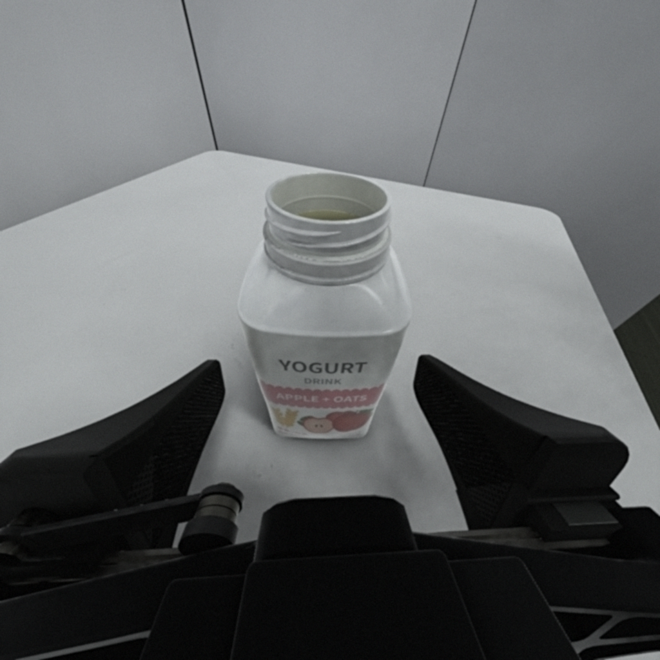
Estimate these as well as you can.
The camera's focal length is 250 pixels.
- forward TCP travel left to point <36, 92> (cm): 26.7
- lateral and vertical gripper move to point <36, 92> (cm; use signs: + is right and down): -29.5, -18.5
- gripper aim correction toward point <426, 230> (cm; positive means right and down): +13.7, -4.9
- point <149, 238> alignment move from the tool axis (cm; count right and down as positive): -18.1, -4.4
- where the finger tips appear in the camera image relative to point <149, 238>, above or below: below
